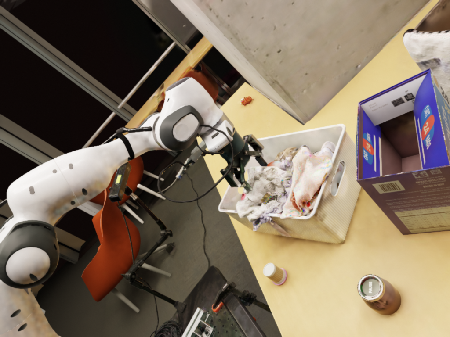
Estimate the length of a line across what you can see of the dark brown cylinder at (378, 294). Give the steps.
Actual span ≈ 6.5 cm
Endpoints: (367, 305), (390, 283)
Span in pixels = √((390 − 367)² + (305 − 283)²) = 32 px
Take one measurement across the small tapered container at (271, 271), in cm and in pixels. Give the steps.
Actual span ≈ 6.4 cm
Endpoints: (264, 266), (284, 279)
Span in pixels = √((284 − 264)² + (279 − 266)²) = 24 px
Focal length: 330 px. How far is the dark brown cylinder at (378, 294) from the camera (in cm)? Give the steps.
Distance from the camera = focal length × actual span / span in pixels = 330 × 6.5 / 32 = 67.0 cm
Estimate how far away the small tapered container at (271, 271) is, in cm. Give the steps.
Distance from the camera = focal length × actual span / span in pixels = 330 × 6.4 / 24 = 88.0 cm
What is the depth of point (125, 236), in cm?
250.0
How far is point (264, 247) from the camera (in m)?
1.055
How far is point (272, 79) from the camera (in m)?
1.170
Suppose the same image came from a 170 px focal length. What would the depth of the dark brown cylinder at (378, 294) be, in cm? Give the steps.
Distance from the camera = focal length × actual span / span in pixels = 170 × 6.5 / 32 = 34.5 cm
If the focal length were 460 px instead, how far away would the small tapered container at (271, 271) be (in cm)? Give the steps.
Distance from the camera = focal length × actual span / span in pixels = 460 × 6.4 / 24 = 122.7 cm
